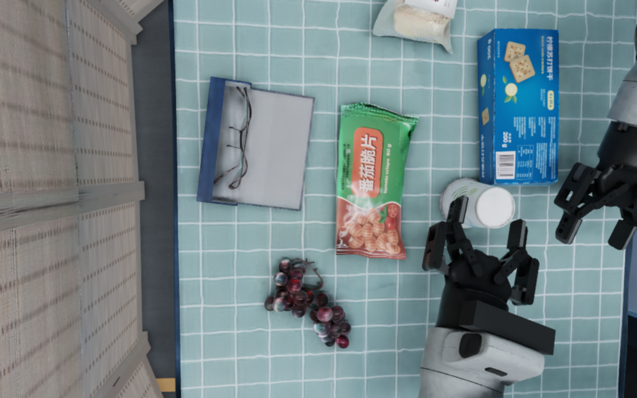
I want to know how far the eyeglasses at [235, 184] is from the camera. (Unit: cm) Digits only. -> 55.7
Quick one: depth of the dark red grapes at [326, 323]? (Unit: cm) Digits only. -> 54.0
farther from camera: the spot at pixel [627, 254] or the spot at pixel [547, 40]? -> spot at pixel [627, 254]
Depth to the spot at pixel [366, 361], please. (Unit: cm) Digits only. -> 60.3
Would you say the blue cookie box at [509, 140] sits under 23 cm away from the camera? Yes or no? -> No.
